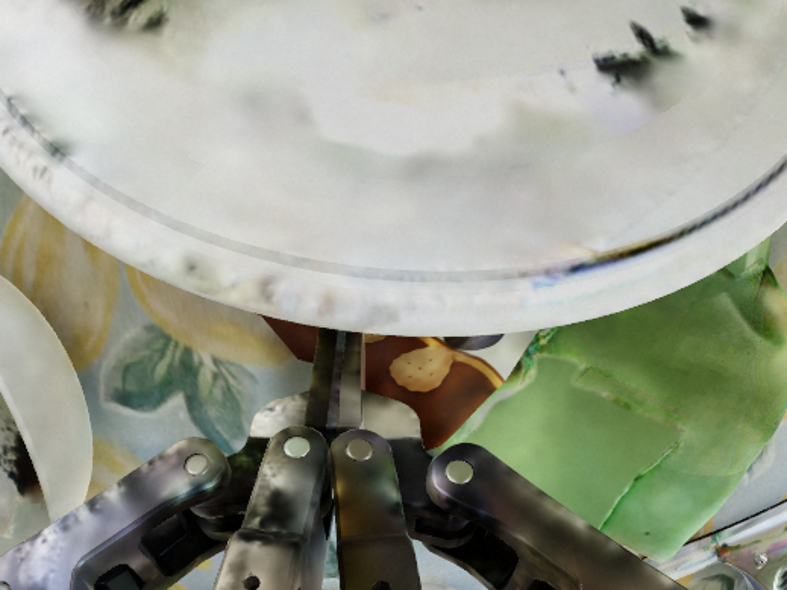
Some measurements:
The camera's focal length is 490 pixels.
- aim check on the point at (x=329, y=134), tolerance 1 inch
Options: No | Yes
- No
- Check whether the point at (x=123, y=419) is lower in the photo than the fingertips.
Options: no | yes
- yes
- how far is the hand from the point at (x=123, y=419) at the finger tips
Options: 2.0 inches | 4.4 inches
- 4.4 inches
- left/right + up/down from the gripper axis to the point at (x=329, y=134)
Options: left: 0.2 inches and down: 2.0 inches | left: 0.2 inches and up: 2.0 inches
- left: 0.2 inches and up: 2.0 inches
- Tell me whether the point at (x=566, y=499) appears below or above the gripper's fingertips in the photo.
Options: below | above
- below
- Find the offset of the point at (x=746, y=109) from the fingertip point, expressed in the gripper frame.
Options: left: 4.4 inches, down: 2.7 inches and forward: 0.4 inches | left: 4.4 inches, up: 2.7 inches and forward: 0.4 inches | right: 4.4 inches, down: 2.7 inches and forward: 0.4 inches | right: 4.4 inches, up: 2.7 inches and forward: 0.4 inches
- right: 4.4 inches, up: 2.7 inches and forward: 0.4 inches
